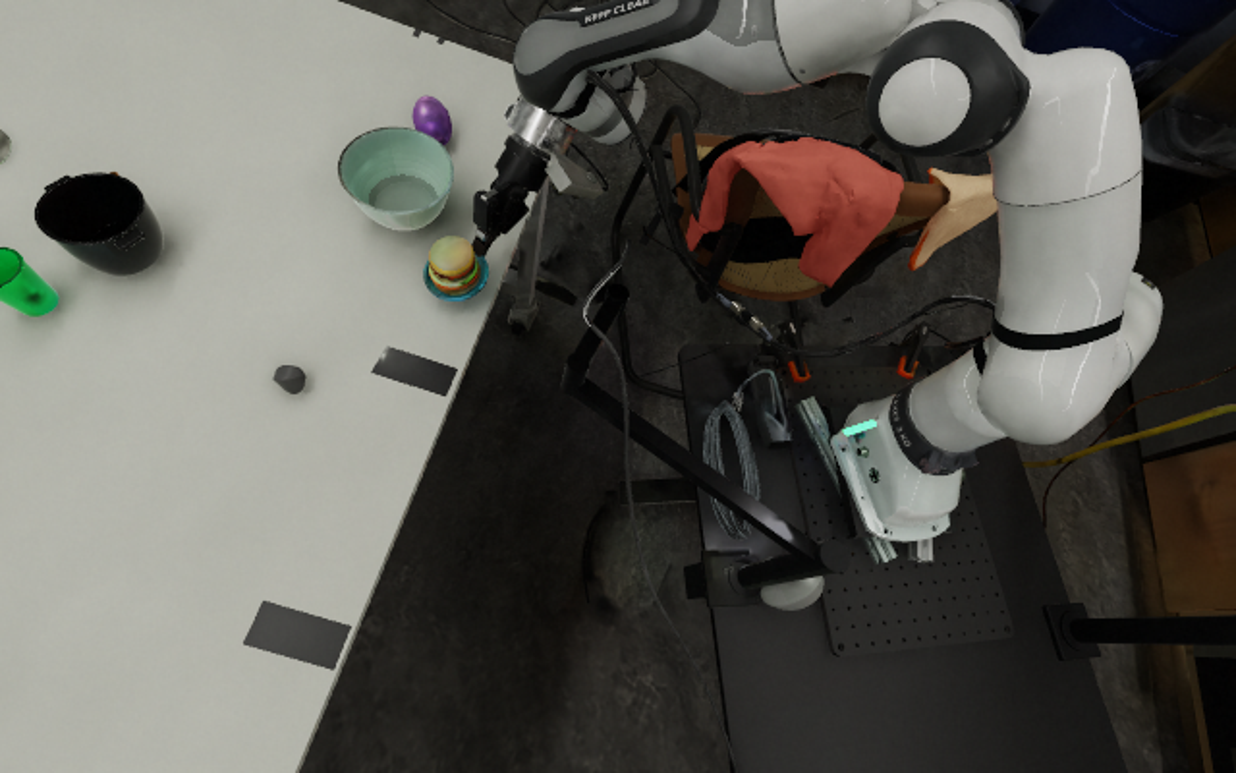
Could you tell me the width of the green bowl?
(A) 23 centimetres (B) 32 centimetres (C) 16 centimetres
C
Roughly how far is the coral sweatshirt at pixel column 827, row 192 from the green bowl at pixel column 402, row 176 in the actual scene?
(A) 39 centimetres (B) 68 centimetres (C) 208 centimetres (D) 119 centimetres
B
For this image, determine the depth of the green bowl.
(A) 96 centimetres (B) 24 centimetres (C) 61 centimetres (D) 38 centimetres
A
